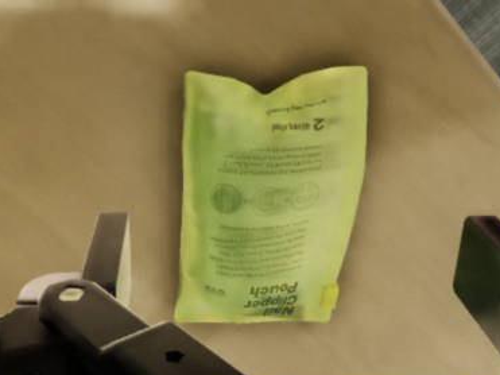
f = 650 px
Along the camera's viewing axis, the green packet is 0.21 m out.
In reality, the green packet is 0.06 m wide.
